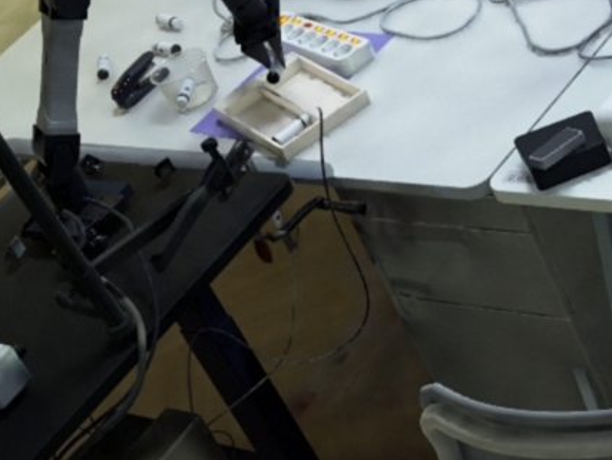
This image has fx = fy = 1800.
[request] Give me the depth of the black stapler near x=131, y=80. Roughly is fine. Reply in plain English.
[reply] It's about 3.5 meters away.
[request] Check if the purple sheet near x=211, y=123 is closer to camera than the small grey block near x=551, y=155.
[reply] No.
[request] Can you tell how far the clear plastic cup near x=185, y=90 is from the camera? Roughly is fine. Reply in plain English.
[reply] The camera is 3.4 meters from the clear plastic cup near x=185, y=90.
